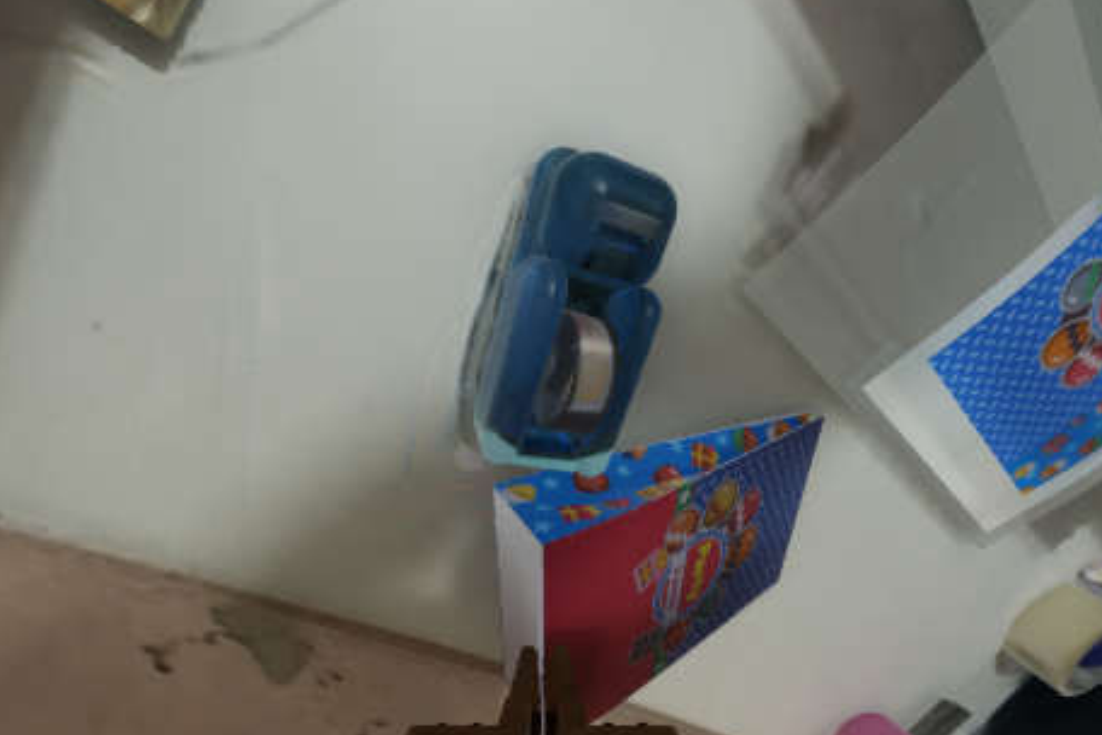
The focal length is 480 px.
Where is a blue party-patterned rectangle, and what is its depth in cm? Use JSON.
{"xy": [1016, 443], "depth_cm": 30.6}
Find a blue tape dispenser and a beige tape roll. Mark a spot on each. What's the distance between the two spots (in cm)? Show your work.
Blue tape dispenser: at (607, 221), depth ≈ 15.6 cm
Beige tape roll: at (1042, 649), depth ≈ 44.9 cm
Gap across the image ≈ 51.7 cm
Depth gap = 44.9 - 15.6 = 29.3 cm
Distance = √(gap across the image² + depth gap²) = √(51.7² + 29.3²) = 59.4 cm
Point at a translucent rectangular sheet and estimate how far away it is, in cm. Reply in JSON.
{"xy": [912, 271], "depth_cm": 22.7}
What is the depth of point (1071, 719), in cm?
50.8
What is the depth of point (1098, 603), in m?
0.45
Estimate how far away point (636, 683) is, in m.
0.25
